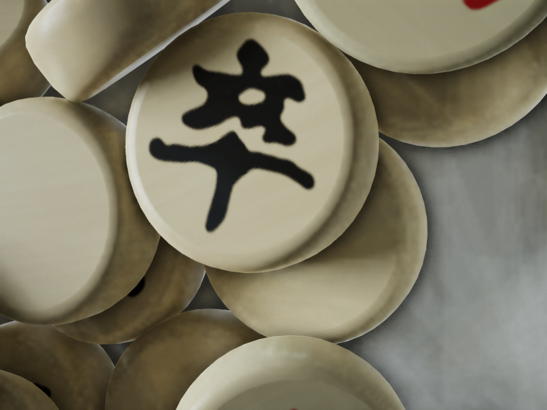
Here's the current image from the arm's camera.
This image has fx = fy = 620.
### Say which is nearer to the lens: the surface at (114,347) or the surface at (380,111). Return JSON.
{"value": "surface at (380,111)"}

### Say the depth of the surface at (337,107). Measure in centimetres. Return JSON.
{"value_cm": 10.0}

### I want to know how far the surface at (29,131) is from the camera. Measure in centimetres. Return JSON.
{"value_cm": 12.0}

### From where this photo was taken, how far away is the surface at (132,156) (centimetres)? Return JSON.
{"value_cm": 11.2}

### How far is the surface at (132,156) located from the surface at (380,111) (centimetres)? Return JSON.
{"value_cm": 4.6}

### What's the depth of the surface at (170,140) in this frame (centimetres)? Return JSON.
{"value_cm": 11.0}

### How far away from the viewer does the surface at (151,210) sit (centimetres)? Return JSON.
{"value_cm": 11.1}

